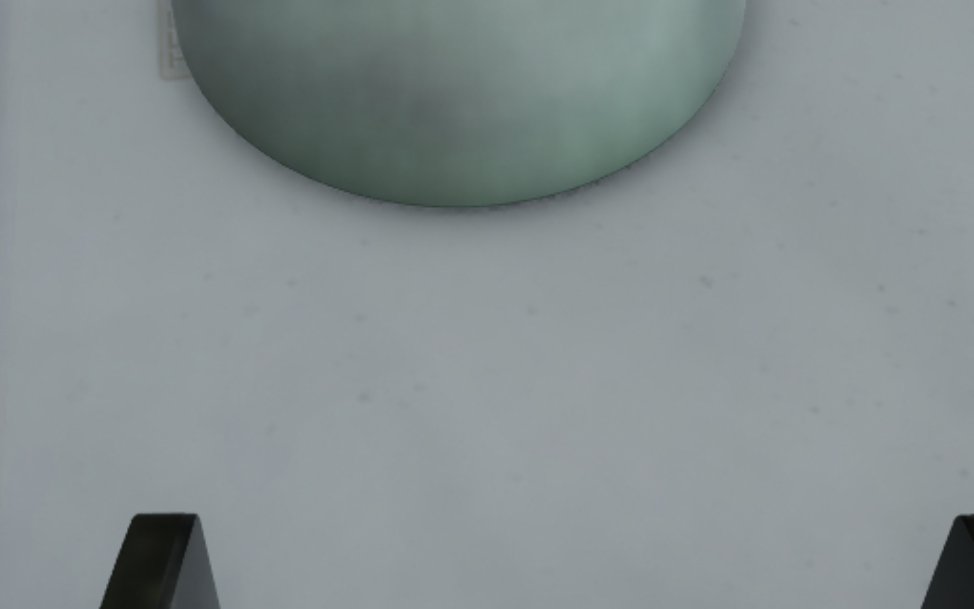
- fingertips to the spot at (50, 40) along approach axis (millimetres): 164
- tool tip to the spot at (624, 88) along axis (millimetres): 118
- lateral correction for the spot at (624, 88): right
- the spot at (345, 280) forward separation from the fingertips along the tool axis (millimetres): 99
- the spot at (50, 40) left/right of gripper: left
